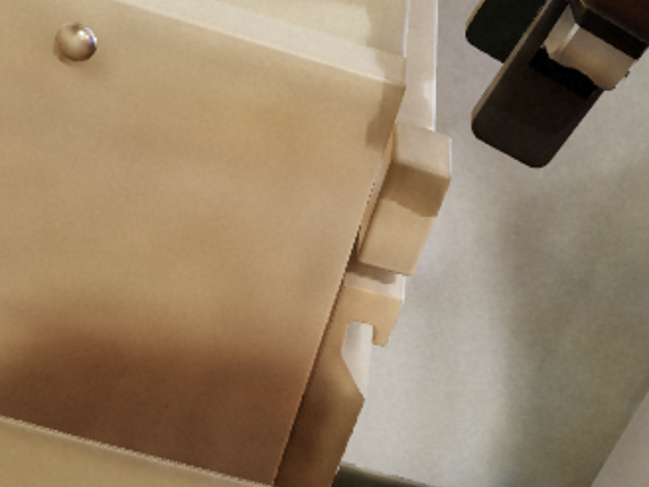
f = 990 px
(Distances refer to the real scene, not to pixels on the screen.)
How far does pixel (478, 426) sit from pixel (565, 152)? Tell me briefly. Close to 30.6 centimeters.
Is pixel (565, 152) more than 100 centimeters from where the picture was taken? No
In this picture, how far from the camera is pixel (269, 271)? Tell me briefly. Somewhere near 28.8 centimeters.
What is the distance between the camera and pixel (50, 34)? Tell me briefly. 25.4 centimeters or so.
If I'm looking through this camera, how far away is pixel (456, 6)? Tell me briefly. Estimated at 73.1 centimeters.
